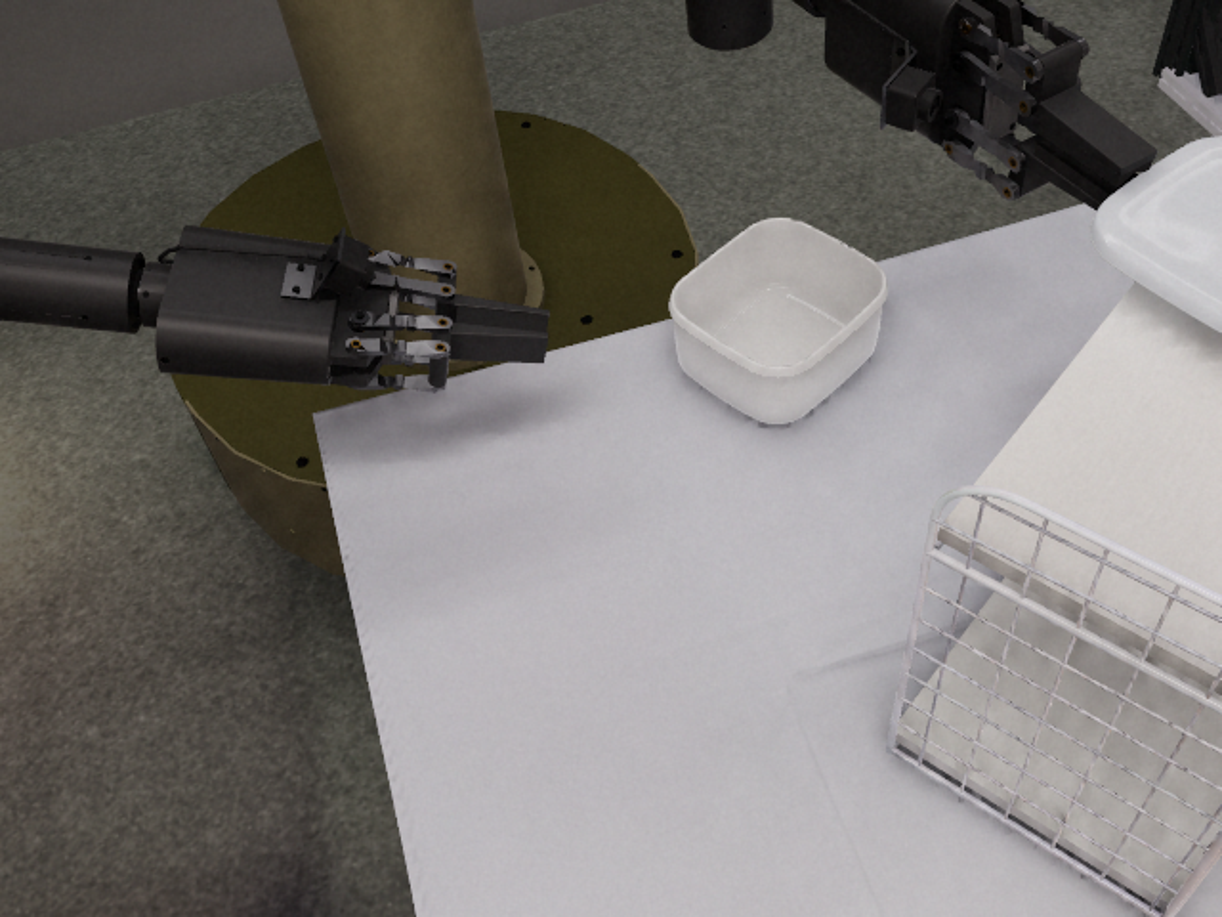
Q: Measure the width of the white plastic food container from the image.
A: 13.7 centimetres.
